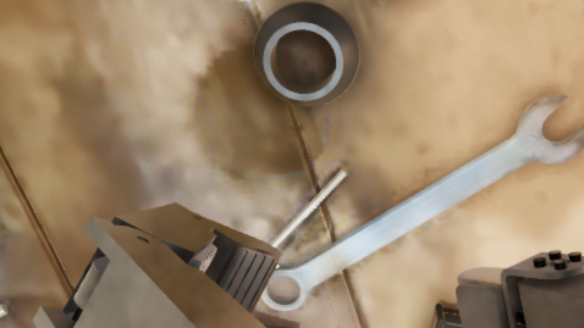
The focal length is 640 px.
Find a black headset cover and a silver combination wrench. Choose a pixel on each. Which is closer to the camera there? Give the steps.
Black headset cover: at (337, 23), depth ≈ 28.2 cm
Silver combination wrench: at (418, 211), depth ≈ 31.4 cm
Depths: 28.2 < 31.4
Closer to the camera: black headset cover
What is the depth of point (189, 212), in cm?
19.2
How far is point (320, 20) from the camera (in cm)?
27.8
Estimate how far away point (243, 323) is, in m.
0.12
